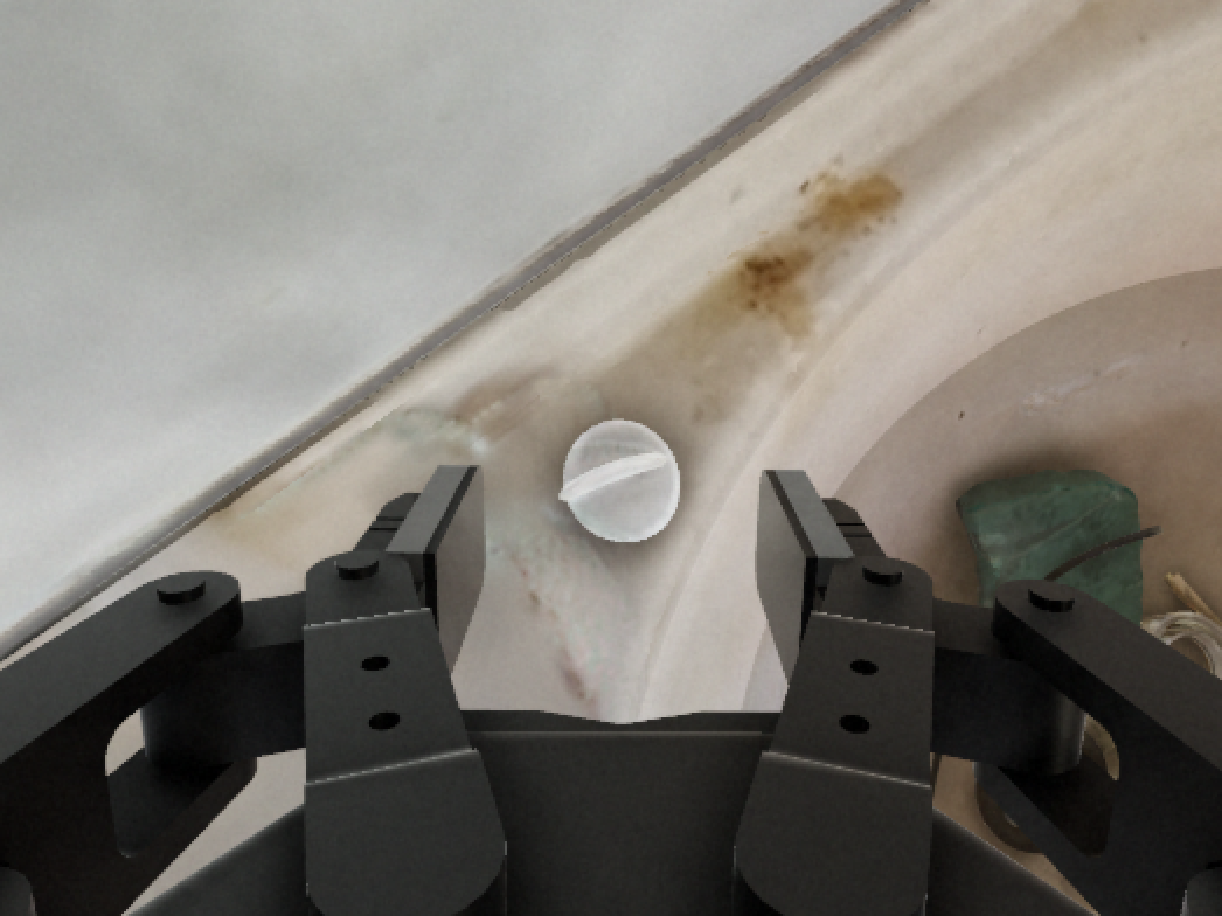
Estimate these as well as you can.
1. Planning a pinch grasp on the small white plug at pixel (611,475): how wide is it?
Approximately 2.5 cm
2. How far does the camera sit from the small white plug at pixel (611,475)?
Approximately 18.1 cm
